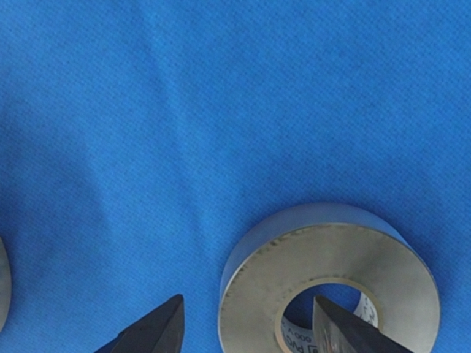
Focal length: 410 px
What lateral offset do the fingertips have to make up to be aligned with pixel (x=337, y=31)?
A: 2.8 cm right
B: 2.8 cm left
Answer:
A
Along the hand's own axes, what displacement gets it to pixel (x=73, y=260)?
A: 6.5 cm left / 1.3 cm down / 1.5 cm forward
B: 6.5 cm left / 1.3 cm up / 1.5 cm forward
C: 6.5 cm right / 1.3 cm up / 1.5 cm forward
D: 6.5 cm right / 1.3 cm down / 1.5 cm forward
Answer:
B
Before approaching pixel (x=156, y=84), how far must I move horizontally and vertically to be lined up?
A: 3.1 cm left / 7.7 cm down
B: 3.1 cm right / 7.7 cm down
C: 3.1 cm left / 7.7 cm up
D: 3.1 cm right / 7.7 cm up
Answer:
C
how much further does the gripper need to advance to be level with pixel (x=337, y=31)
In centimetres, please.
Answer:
1.0 cm
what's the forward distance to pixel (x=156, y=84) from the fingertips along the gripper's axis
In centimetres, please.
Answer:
1.1 cm
